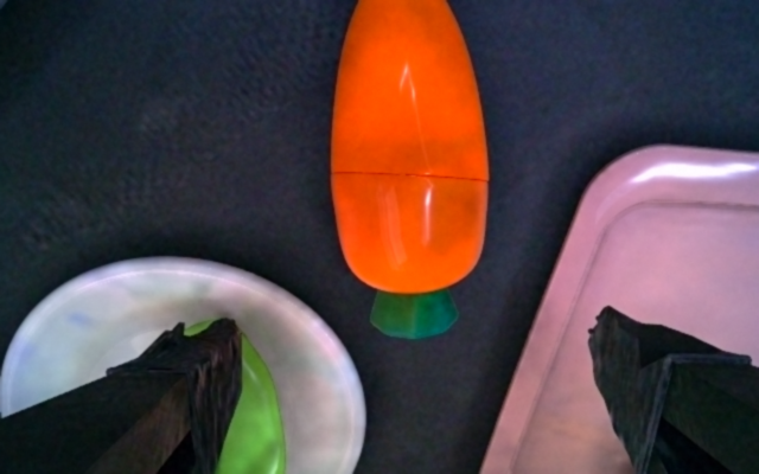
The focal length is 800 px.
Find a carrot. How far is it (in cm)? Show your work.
Pixel: (429, 132)
Edge pixels: (331, 169), (488, 169)
Size in the image = 488 - 331 = 157 px
Physical size: about 3.5 cm
Depth = focal length * physical size / size in the image = 800 * 3.5 / 157 = 17.8 cm
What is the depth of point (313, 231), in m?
0.210
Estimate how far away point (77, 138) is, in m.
0.197
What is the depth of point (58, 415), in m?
0.100
